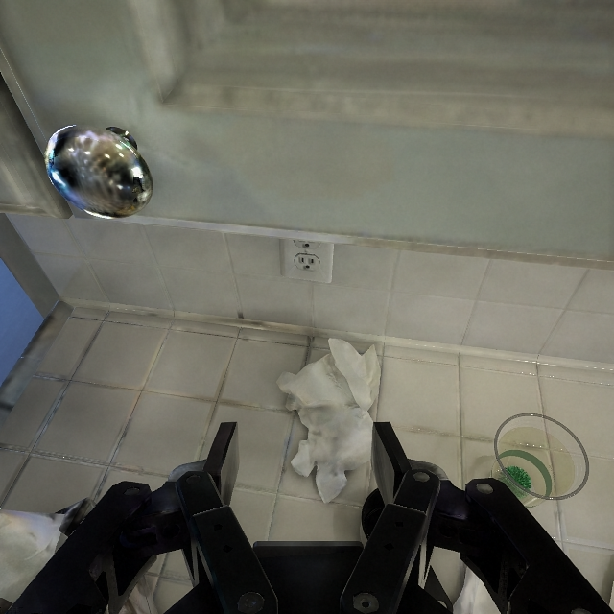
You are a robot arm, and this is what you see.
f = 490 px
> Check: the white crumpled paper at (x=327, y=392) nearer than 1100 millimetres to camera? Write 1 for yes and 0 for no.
1
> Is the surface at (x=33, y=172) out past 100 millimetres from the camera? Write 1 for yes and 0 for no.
1
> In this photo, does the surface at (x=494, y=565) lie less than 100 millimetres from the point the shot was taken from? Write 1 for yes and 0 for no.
0
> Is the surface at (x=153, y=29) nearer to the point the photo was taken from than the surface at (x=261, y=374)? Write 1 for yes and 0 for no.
1
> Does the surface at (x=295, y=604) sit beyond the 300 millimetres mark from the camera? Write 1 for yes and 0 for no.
0
